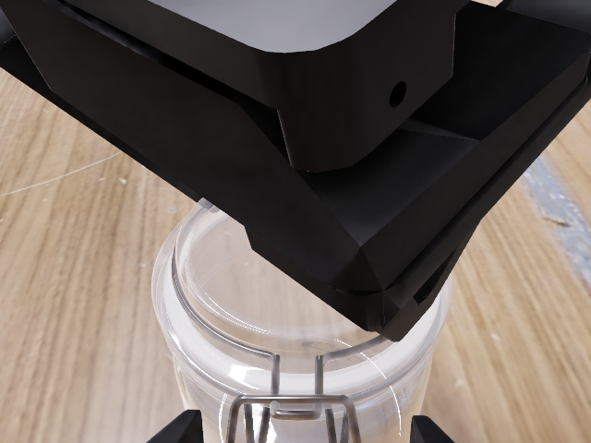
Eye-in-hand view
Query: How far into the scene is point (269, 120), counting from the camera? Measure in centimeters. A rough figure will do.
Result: 6
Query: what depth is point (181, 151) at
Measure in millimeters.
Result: 72
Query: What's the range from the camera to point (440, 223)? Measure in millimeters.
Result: 63
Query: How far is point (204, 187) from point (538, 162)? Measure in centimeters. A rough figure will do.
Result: 29
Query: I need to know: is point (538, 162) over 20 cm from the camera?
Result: yes
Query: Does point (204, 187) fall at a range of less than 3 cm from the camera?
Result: no
